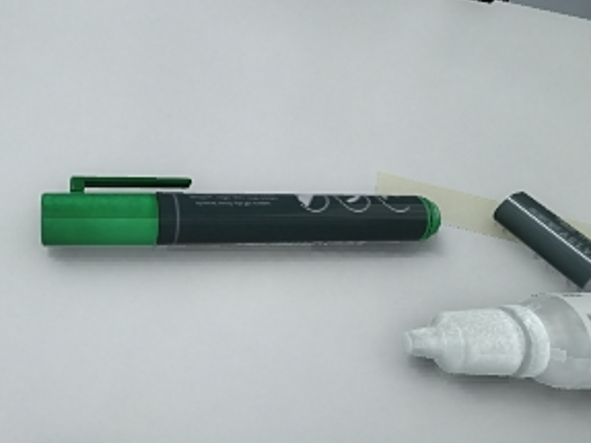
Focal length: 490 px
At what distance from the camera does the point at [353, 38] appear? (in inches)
14.5 inches
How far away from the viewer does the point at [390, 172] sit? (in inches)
8.7 inches
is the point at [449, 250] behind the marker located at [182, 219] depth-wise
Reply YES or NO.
YES
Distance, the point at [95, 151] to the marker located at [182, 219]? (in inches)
2.4 inches
